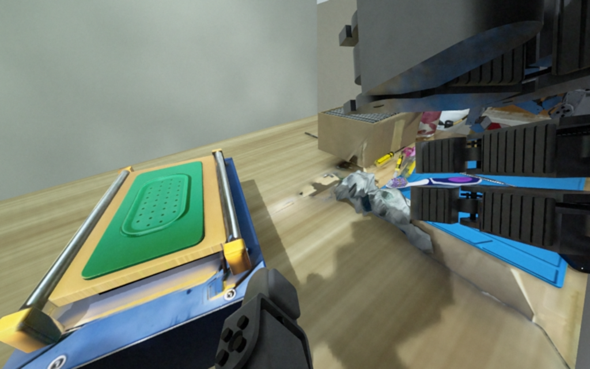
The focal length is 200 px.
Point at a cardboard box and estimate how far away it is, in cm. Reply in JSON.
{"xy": [393, 131], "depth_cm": 47.3}
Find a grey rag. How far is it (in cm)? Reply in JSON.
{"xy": [397, 203], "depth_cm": 31.0}
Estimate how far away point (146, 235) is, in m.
0.165
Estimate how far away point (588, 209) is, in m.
0.082
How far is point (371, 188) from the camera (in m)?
0.365
